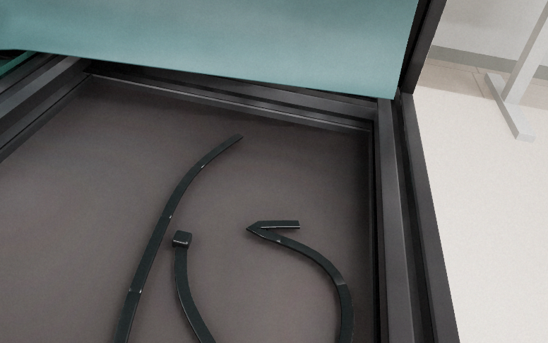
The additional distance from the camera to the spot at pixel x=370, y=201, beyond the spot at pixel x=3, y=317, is 6.1 cm.
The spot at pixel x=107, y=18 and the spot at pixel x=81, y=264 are 12.8 cm apart.
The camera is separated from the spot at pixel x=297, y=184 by 19.2 cm.
